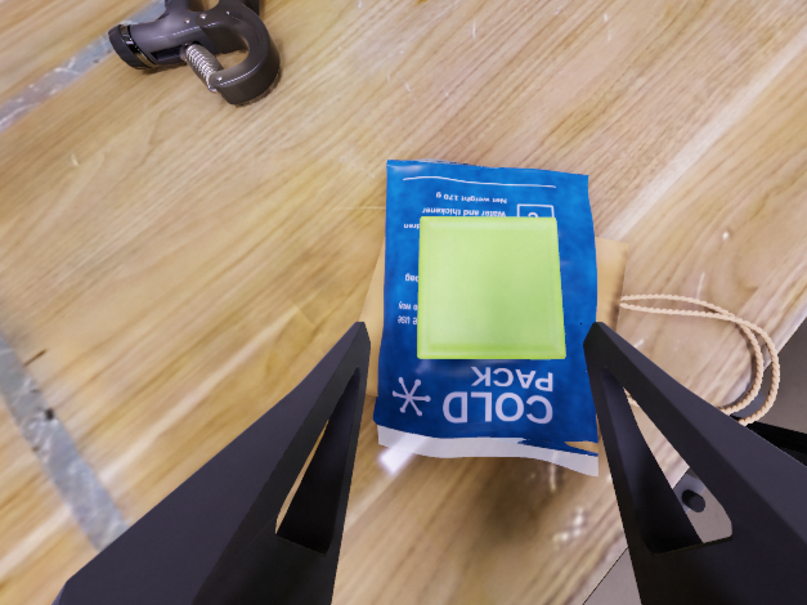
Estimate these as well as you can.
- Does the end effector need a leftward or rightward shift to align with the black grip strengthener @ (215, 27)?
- left
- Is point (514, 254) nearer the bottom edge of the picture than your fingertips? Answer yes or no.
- no
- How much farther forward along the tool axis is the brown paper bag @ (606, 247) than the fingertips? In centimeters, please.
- ~7.9 cm
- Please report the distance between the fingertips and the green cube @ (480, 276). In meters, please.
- ~0.021 m
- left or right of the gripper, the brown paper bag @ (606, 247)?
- right
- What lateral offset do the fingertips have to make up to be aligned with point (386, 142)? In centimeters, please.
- 5.3 cm to the left
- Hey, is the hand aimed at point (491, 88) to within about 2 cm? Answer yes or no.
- no
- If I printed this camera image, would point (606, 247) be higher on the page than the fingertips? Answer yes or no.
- yes
